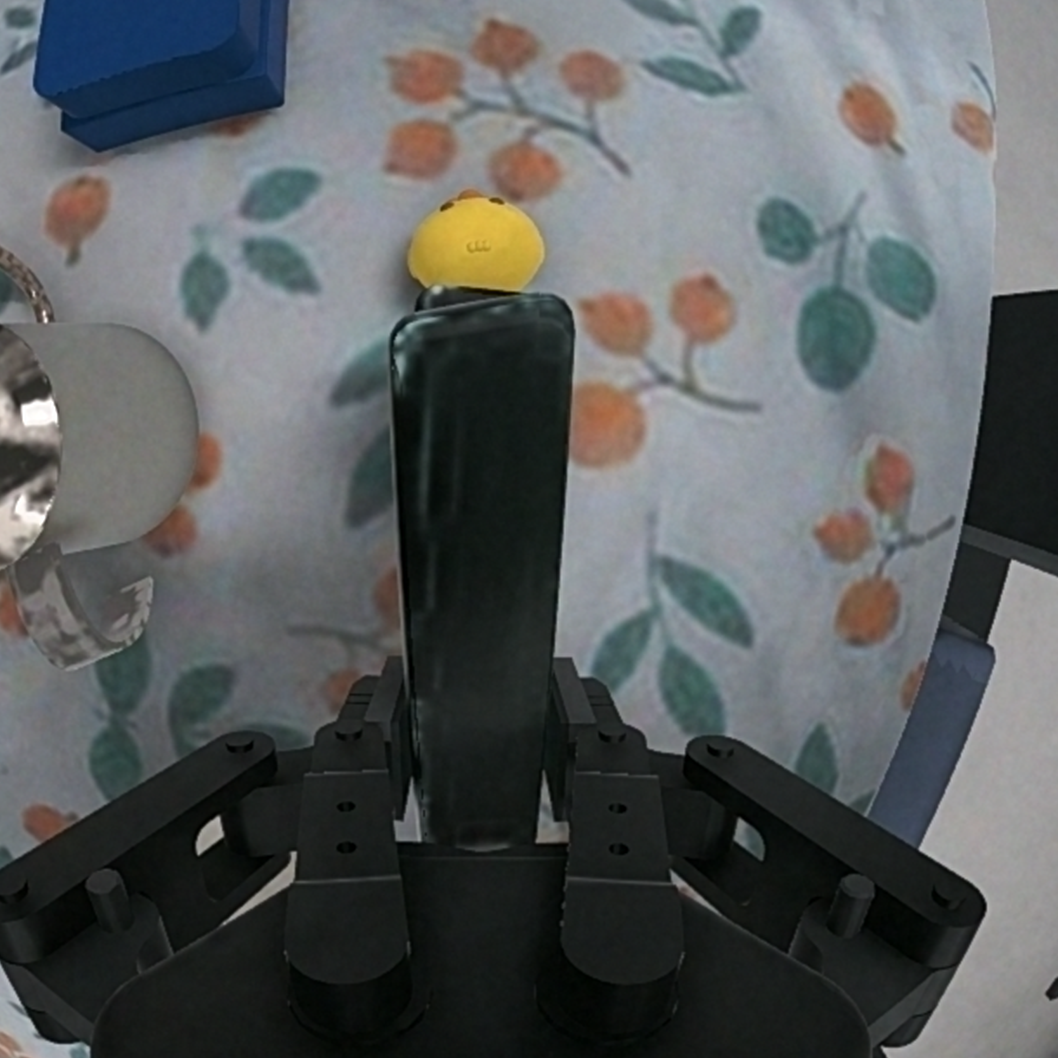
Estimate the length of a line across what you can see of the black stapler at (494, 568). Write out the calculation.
Physical span ~ 2.8 cm
Opposite edges: (397, 564), (560, 572)
Span in the image = sqrt((560 - 397)**2 + (572 - 564)**2) = 163 px
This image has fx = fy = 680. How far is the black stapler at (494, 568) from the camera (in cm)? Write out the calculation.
Depth = focal length * physical span / span in the image = 680 * 2.8 / 163 = 11.7 cm
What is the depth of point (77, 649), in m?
0.152
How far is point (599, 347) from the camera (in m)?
0.197
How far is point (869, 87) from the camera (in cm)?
16.7
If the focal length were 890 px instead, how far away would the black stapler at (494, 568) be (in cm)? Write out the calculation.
Depth = focal length * physical span / span in the image = 890 * 2.8 / 163 = 15.3 cm
